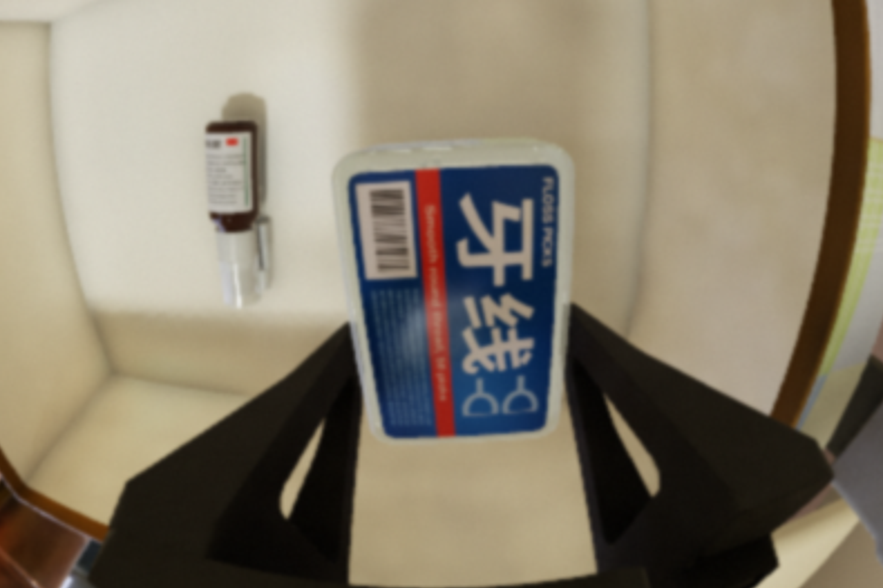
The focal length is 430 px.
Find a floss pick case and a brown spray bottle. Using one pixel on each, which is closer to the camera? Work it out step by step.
Floss pick case: at (459, 334), depth ≈ 10.3 cm
Brown spray bottle: at (240, 242), depth ≈ 17.2 cm
Comparison: 10.3 < 17.2
Answer: floss pick case
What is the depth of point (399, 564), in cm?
13.1
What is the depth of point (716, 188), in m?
0.13
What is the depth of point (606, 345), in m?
0.08
